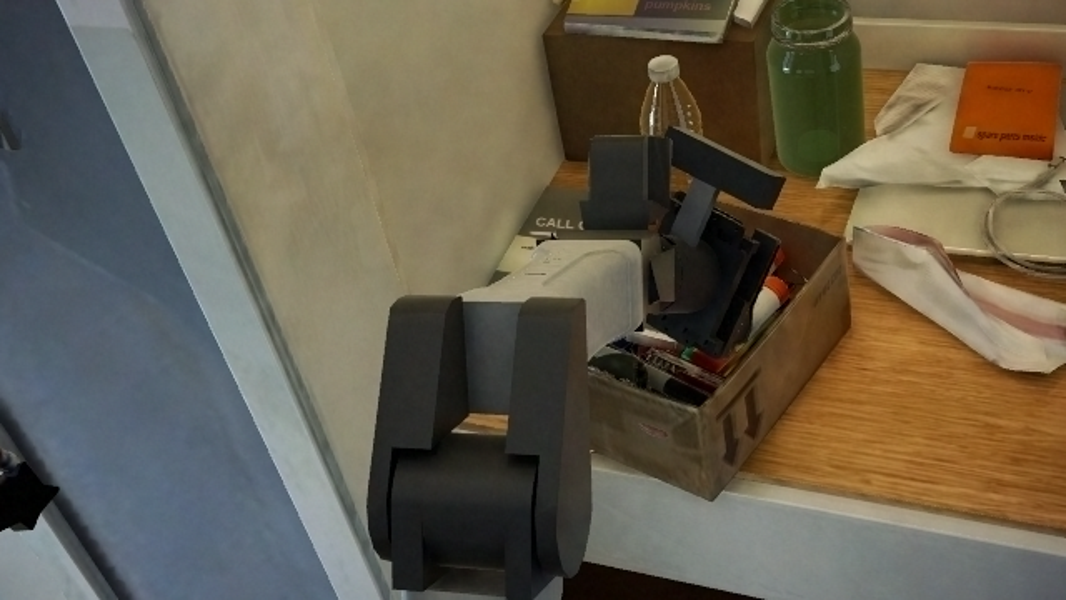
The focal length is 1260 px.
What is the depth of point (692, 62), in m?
1.26
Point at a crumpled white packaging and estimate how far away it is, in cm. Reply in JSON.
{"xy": [1000, 312], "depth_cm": 110.5}
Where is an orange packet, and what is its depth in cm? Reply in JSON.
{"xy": [1008, 114], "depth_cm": 126.7}
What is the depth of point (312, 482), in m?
1.03
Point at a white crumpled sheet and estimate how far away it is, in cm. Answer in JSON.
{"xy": [878, 162], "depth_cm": 124.0}
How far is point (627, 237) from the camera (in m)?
0.79
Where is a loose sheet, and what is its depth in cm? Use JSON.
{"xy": [998, 167], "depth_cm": 122.1}
